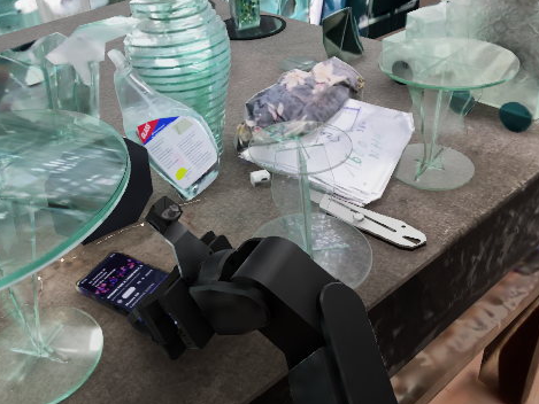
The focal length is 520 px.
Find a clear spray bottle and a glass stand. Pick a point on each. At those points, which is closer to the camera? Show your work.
Clear spray bottle: at (148, 116), depth: about 71.3 cm
Glass stand: at (431, 85), depth: about 61.9 cm
Comparison: 61.9 < 71.3
Answer: glass stand
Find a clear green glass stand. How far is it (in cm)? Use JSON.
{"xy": [302, 172], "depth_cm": 52.0}
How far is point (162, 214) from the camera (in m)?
0.498
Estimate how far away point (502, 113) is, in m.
0.832
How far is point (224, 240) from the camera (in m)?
0.556
